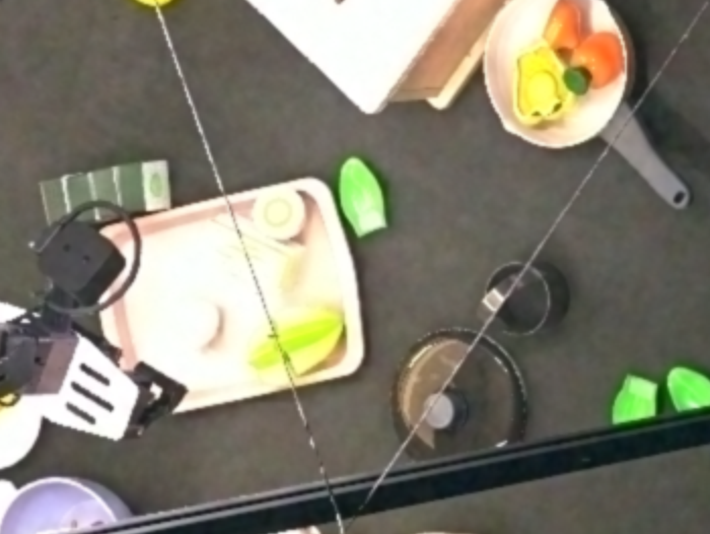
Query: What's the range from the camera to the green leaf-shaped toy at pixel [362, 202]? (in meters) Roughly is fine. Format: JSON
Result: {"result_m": 4.4}
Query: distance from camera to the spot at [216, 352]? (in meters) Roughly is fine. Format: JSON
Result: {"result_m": 4.5}
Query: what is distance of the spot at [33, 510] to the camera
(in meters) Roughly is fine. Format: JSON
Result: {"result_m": 4.6}
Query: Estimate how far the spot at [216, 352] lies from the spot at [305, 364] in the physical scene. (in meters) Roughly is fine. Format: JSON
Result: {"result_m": 0.1}
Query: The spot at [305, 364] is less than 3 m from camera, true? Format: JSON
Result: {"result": false}
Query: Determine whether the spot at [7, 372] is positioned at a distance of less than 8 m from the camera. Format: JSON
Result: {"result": true}
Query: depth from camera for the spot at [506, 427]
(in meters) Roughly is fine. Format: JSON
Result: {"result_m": 4.4}
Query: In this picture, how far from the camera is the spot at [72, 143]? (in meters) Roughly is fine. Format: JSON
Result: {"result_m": 4.6}
